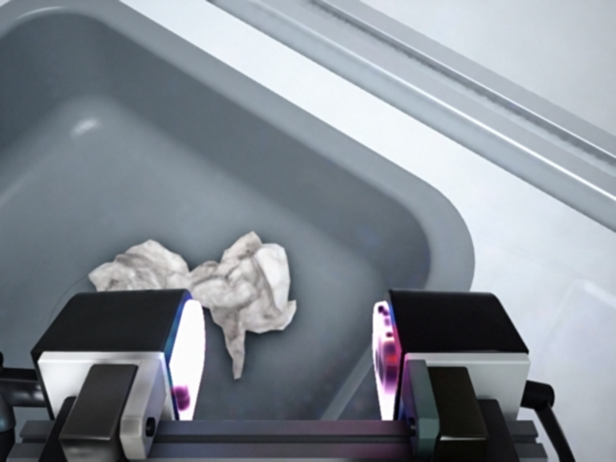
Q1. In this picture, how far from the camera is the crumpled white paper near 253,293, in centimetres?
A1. 26.2

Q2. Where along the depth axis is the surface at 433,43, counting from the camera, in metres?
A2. 0.251

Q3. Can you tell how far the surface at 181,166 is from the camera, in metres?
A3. 0.301

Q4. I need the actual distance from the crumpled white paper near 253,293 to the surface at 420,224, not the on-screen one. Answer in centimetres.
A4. 8.1

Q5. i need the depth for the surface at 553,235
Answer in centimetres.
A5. 22.9

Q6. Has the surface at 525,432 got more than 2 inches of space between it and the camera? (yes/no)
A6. yes

